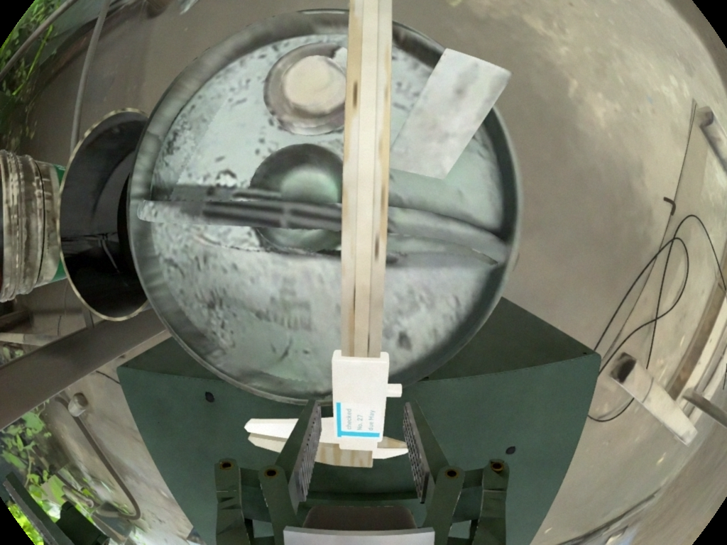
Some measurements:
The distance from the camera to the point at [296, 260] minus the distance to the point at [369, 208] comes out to 5.1 cm.
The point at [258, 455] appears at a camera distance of 25.2 cm.
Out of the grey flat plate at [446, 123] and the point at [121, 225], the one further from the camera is the point at [121, 225].
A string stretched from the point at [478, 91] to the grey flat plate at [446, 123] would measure 3.0 cm.
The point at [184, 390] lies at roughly 24.6 cm from the camera.
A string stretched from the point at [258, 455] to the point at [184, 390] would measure 10.3 cm.
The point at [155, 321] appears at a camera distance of 54.7 cm.
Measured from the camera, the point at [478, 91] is 14.4 cm away.
